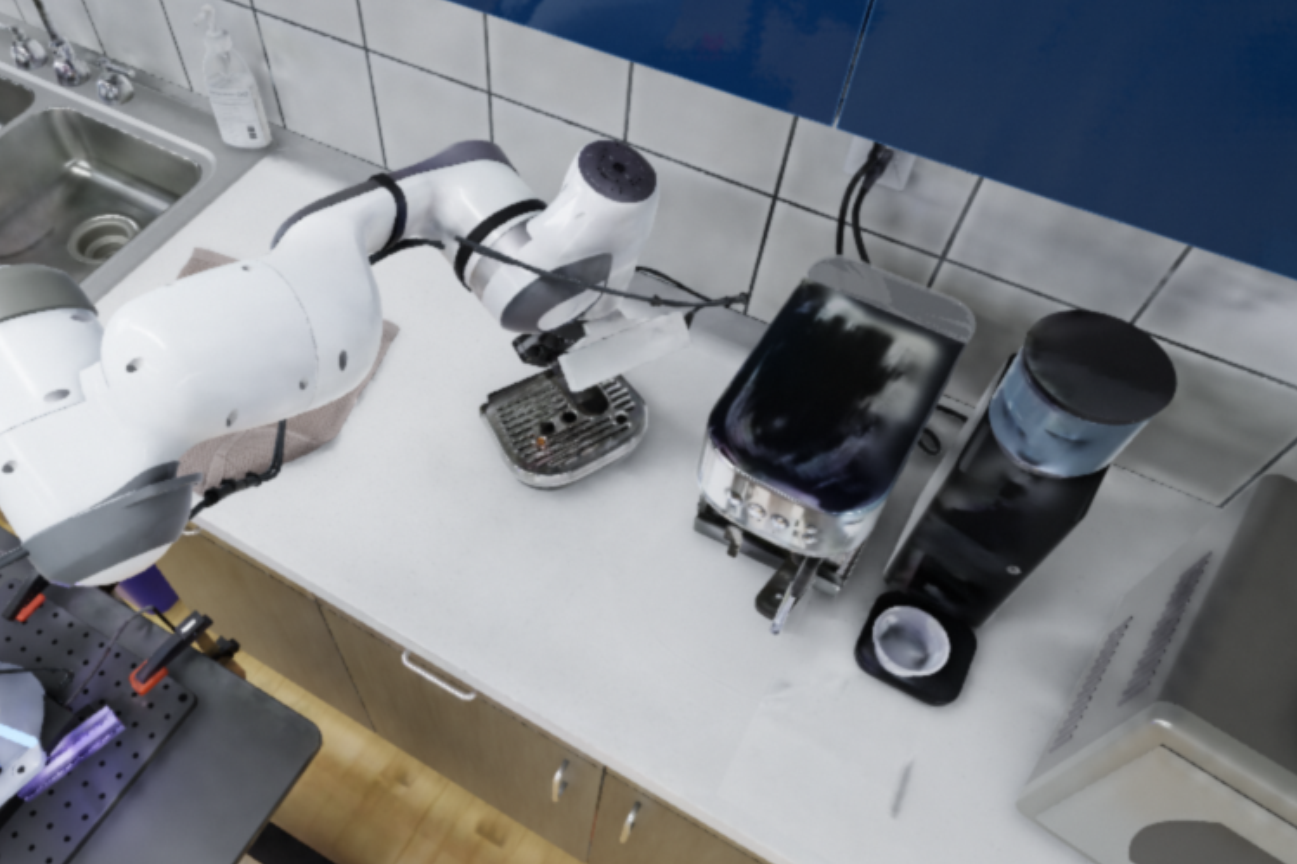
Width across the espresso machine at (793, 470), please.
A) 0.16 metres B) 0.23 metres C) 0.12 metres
A

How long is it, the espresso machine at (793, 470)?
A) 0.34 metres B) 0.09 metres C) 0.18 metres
A

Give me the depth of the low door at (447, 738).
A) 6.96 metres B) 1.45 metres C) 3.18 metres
B

